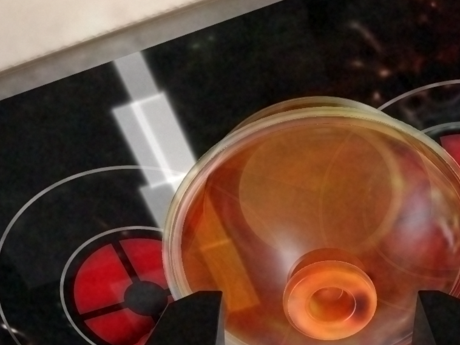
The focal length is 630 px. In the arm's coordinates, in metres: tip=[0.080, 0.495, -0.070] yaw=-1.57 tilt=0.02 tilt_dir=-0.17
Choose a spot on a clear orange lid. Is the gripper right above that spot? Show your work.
Clear orange lid: pixel (278, 252)
Spot straight below the gripper: (314, 285)
Offset right in the image ≈ -0.009 m
Offset up in the image ≈ 0.008 m
Image right, in the arm's axes = (cos(yaw), sin(yaw)) = (cos(-1.57), sin(-1.57)) = (0.001, -1.000)
Image up, in the arm's axes = (-sin(yaw), cos(yaw)) = (1.000, 0.001)
Move = offset right × image right + offset up × image up = -0.009 × (0.001, -1.000) + 0.008 × (1.000, 0.001) = (0.008, 0.009) m
Goal = tip + move = (0.080, 0.495) + (0.008, 0.009) = (0.088, 0.504) m
Length of the move = √(0.008² + 0.009²) = 0.012 m
Lined up (within 0.02 m)? 0.012 < 0.02, so yes
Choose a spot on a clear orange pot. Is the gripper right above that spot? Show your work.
Clear orange pot: pixel (321, 105)
Spot straight below the gripper: (314, 285)
Offset right in the image ≈ 0.003 m
Offset up in the image ≈ 0.038 m
Image right, in the arm's axes = (cos(yaw), sin(yaw)) = (cos(-1.57), sin(-1.57)) = (0.001, -1.000)
Image up, in the arm's axes = (-sin(yaw), cos(yaw)) = (1.000, 0.001)
Move = offset right × image right + offset up × image up = 0.003 × (0.001, -1.000) + 0.038 × (1.000, 0.001) = (0.038, -0.003) m
Goal = tip + move = (0.080, 0.495) + (0.038, -0.003) = (0.118, 0.492) m
Length of the move = √(0.038² + (-0.003)²) = 0.038 m
Lined up (within 0.02 m)? 0.038 ≥ 0.02, so no
